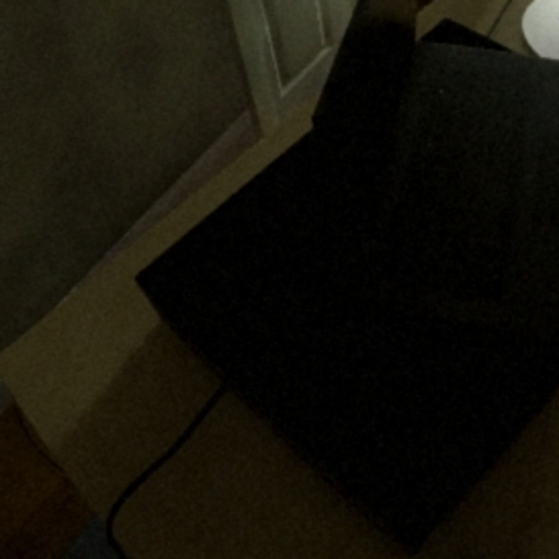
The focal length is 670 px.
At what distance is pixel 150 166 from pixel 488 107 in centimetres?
125.0

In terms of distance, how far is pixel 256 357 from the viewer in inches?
22.47

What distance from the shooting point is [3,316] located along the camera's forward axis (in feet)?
5.20

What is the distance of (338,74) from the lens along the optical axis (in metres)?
0.39

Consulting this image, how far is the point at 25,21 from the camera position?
3.918 ft

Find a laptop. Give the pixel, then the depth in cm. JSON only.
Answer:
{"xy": [527, 162], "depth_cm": 60.4}

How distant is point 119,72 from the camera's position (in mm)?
1480

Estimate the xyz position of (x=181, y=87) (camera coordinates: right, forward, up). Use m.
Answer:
(-0.259, 1.682, 0.499)

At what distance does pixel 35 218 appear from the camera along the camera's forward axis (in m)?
1.51

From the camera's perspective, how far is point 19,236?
4.908ft

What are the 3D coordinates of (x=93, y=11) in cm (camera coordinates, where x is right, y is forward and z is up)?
(-40.6, 131.7, 56.7)

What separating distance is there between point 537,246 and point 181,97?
1.32 metres

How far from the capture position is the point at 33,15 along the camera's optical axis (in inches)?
47.30

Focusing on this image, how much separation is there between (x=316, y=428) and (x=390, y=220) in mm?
199
